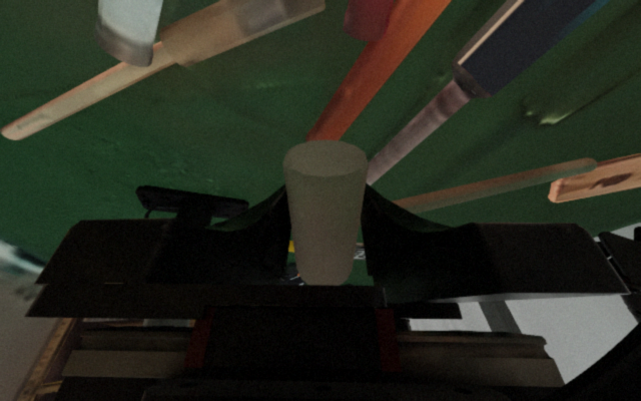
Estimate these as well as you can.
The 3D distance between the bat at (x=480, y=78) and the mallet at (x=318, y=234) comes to 0.26 metres.
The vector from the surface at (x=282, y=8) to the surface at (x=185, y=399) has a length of 0.24 metres.
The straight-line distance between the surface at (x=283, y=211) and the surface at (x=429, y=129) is 0.26 metres.
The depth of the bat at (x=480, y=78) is 0.23 metres.
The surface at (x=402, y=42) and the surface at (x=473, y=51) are 0.08 metres apart.
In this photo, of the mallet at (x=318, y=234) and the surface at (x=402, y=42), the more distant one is the surface at (x=402, y=42).
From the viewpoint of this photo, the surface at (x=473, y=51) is 0.20 metres away.
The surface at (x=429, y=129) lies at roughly 0.28 metres from the camera.
